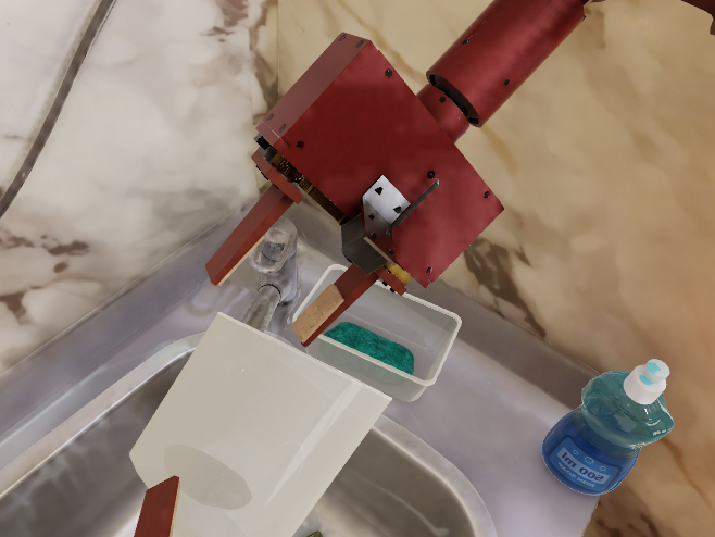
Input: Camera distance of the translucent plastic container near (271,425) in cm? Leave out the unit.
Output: 30.9
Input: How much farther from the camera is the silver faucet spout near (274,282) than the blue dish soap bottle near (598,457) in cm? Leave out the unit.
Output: 10.8
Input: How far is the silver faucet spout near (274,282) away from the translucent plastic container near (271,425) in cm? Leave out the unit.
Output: 40.4
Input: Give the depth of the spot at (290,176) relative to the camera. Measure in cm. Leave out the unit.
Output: 33.2
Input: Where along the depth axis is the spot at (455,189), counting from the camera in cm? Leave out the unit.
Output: 35.7
